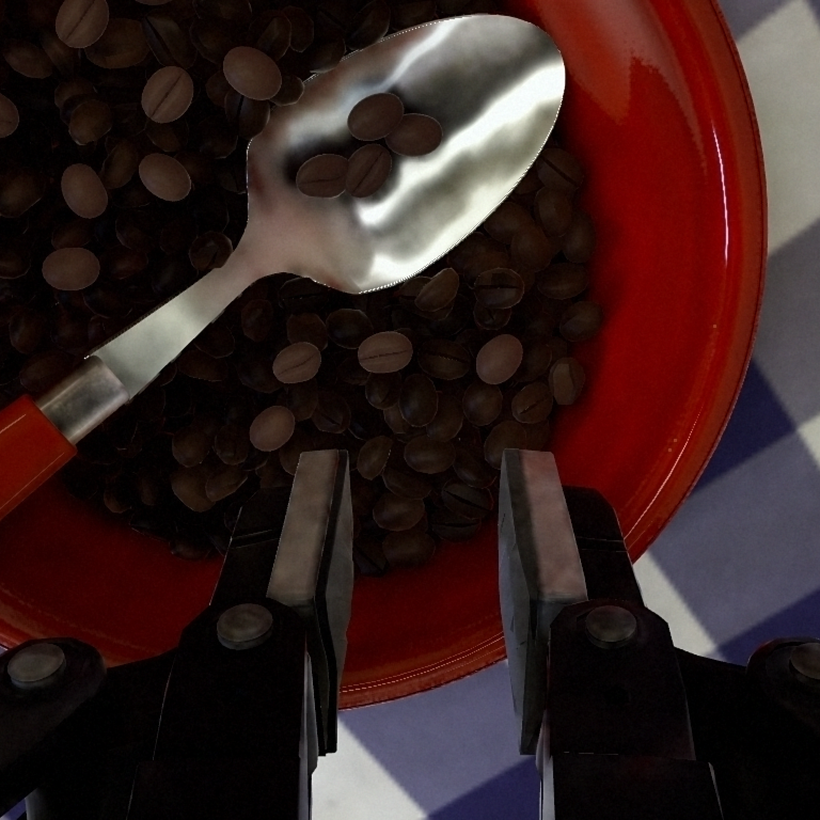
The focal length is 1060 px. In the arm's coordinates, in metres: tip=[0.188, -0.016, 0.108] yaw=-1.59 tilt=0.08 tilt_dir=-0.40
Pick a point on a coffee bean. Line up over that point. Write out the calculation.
Coffee bean: pixel (273, 436)
Spot straight below the gripper: (420, 379)
Offset right in the picture ≈ -0.027 m
Offset up in the picture ≈ -0.009 m
Picture right, in the arm's axes = (cos(yaw), sin(yaw)) = (cos(-1.59), sin(-1.59)) = (-0.019, -1.000)
Picture up, in the arm's axes = (-sin(yaw), cos(yaw)) = (1.000, -0.019)
Move = offset right × picture right + offset up × picture up = -0.027 × (-0.019, -1.000) + (-0.009) × (1.000, -0.019) = (-0.008, 0.027) m
New position = tip + move = (0.188, -0.016) + (-0.008, 0.027) = (0.180, 0.011) m
Length of the move = √((-0.008)² + 0.027²) = 0.028 m
Lined up to begin with (within 0.02 m)? 0.028 ≥ 0.02, so no
